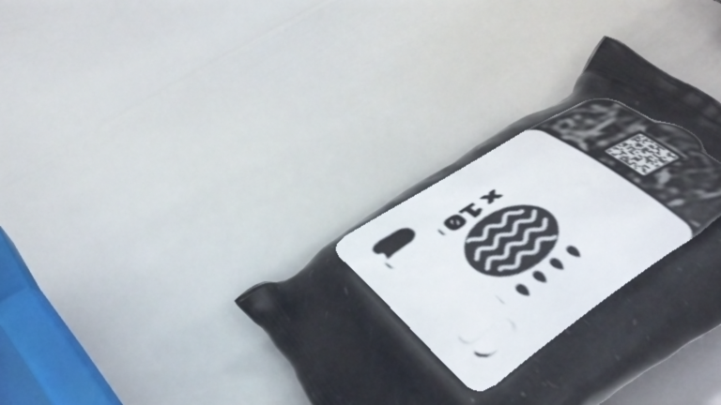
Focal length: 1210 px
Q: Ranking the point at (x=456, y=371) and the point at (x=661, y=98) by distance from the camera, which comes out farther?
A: the point at (x=661, y=98)
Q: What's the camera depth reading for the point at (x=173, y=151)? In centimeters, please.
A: 36.7 cm
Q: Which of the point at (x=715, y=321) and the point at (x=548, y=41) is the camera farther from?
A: the point at (x=548, y=41)
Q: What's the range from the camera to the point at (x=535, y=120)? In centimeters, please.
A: 31.7 cm
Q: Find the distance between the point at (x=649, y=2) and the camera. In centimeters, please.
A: 38.5 cm
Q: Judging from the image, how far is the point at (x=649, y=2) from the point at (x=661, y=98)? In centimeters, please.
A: 7.7 cm
